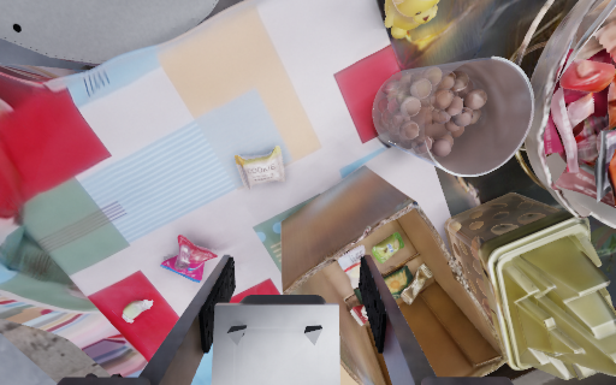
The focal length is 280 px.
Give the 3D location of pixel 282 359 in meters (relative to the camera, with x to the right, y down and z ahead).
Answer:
(-0.005, 0.035, 0.059)

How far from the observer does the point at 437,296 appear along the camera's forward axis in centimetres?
42.0

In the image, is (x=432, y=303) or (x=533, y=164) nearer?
(x=533, y=164)

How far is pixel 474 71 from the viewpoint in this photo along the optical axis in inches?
10.83

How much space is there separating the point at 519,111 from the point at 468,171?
0.225 feet

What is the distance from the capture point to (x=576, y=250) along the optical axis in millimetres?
308

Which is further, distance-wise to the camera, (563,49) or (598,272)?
(598,272)

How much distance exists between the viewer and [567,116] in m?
0.290

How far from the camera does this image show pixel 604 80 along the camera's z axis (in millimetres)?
259

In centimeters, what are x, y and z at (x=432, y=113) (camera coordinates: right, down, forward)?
(13.6, -8.6, 30.1)

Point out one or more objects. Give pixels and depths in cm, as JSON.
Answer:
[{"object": "pink snack packet", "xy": [185, 262], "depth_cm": 37.0}]

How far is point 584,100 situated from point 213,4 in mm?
486

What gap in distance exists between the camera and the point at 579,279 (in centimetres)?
28.7

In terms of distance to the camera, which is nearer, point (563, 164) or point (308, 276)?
point (308, 276)

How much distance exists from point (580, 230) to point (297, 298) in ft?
1.344

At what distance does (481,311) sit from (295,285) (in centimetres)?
19.5

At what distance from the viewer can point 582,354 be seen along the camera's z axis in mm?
301

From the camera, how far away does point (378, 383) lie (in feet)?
1.150
